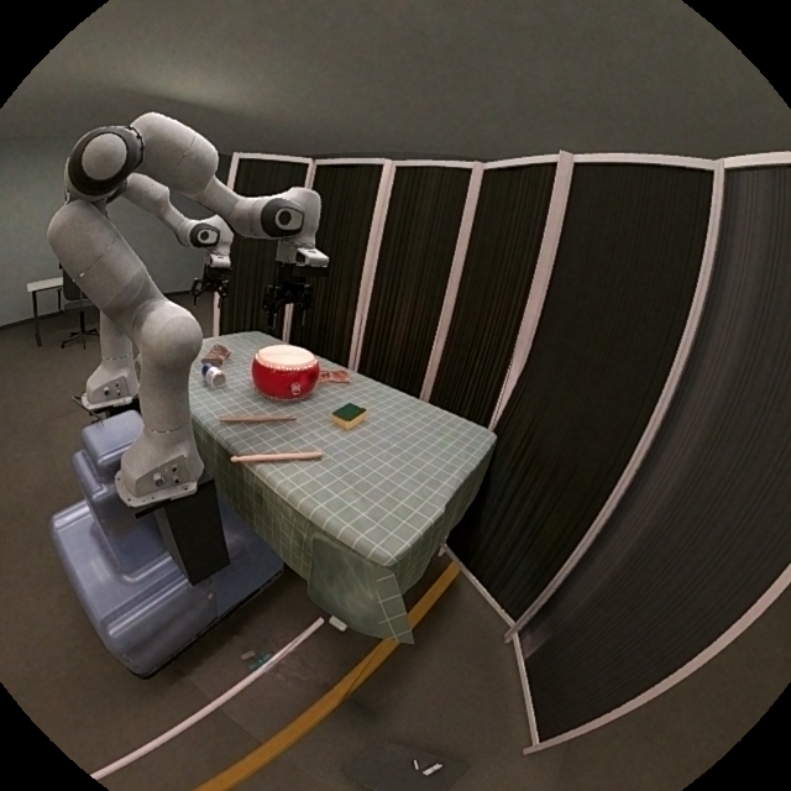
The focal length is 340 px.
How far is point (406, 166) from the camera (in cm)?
140.2
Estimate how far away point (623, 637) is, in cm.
53.7
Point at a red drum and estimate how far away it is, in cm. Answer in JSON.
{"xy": [276, 366], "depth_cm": 101.4}
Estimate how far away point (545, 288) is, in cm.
99.0
